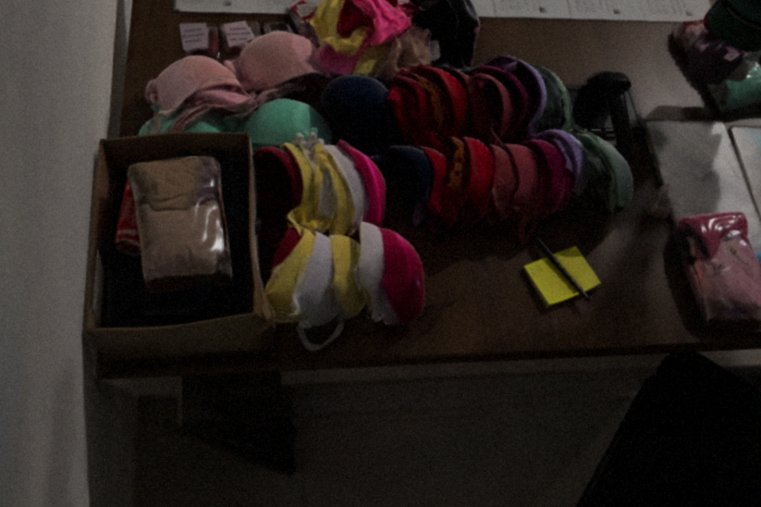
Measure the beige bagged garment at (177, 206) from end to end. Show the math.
Actual size ≈ 19.8 cm
Edges: (172, 158), (187, 289)
Apparent size = √((187 - 172)² + (289 - 158)²) = 132 px
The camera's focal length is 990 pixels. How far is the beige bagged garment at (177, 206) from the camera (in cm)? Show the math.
Depth = focal length × actual size / apparent size = 990 × 19.8 / 132 = 148.5 cm
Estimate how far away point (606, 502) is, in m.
1.712
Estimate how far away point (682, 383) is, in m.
1.864
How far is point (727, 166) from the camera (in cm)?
173.8
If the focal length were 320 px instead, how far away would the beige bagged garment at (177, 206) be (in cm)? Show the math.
Depth = focal length × actual size / apparent size = 320 × 19.8 / 132 = 48.0 cm
